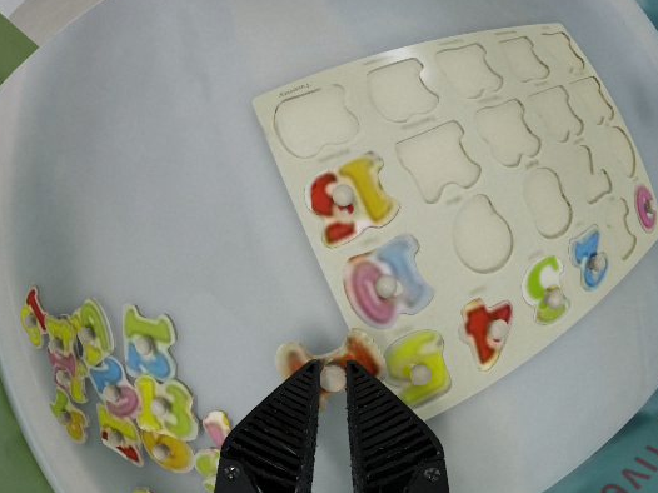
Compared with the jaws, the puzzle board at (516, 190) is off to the right.
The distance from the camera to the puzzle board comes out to 6.5 inches.
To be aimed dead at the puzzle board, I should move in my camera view up.
